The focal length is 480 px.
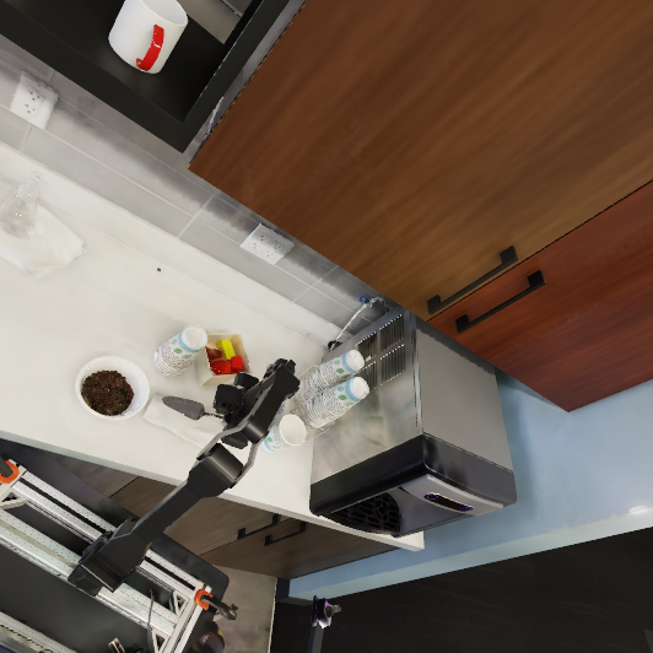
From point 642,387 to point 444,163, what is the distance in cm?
91.4

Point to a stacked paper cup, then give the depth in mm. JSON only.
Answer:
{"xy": [334, 403], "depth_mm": 1333}

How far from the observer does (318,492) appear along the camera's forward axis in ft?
4.499

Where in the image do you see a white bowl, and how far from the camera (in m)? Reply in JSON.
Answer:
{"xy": [139, 387], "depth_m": 1.194}

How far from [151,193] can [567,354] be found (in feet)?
3.746

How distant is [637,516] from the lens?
114.4 cm

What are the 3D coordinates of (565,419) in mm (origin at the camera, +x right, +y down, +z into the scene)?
(713, 276, 1367)

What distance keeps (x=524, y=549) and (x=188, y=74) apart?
149.2 centimetres

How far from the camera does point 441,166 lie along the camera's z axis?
76.6 cm

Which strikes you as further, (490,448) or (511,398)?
(511,398)

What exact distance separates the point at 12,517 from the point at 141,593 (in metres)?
0.291

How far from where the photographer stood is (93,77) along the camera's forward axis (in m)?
0.730

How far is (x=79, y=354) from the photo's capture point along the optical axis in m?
1.184

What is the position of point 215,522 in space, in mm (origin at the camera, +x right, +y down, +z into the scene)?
(-327, 592, 1504)

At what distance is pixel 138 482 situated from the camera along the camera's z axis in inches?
50.24

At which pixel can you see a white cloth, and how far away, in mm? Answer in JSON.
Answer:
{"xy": [47, 247], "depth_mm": 1251}

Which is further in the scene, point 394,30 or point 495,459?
point 495,459

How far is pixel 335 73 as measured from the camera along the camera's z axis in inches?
26.19

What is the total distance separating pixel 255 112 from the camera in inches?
28.39

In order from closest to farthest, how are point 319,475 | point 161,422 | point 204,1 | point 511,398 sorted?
point 204,1
point 161,422
point 319,475
point 511,398
